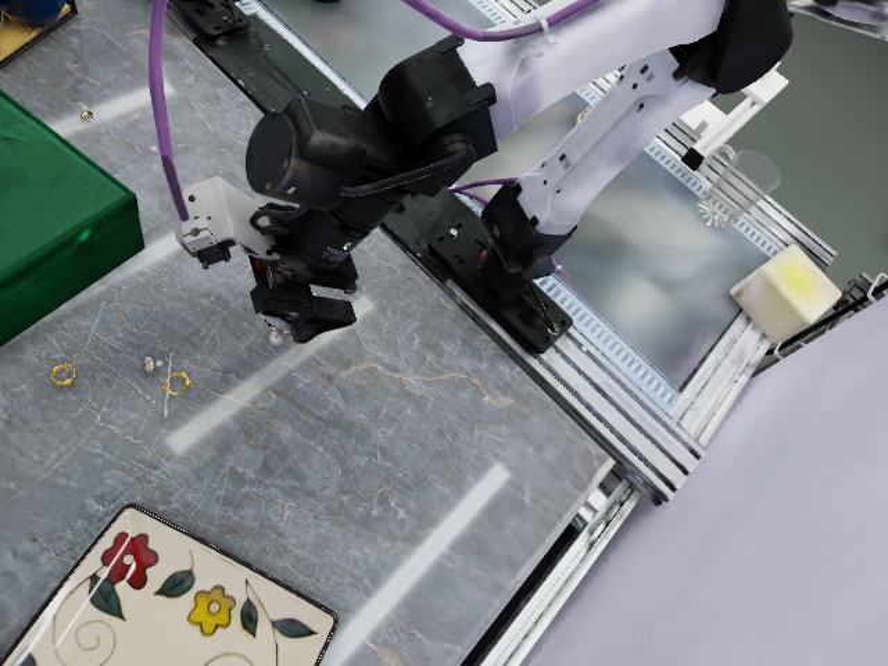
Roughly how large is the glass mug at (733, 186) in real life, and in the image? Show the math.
Physical size ≈ 10.6 cm
Endpoints: (707, 154), (750, 207)
Size in pixels = √((750 - 707)² + (207 - 154)²) = 68 px
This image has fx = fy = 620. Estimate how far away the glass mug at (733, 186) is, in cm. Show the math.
Distance from the camera = focal length × physical size / size in pixels = 620 × 10.6 / 68 = 96.6 cm
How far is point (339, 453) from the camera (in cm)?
62.6
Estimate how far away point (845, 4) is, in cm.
63.4
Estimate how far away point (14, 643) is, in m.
0.460
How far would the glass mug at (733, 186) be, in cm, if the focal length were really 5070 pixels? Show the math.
Distance from the camera = focal length × physical size / size in pixels = 5070 × 10.6 / 68 = 790.3 cm
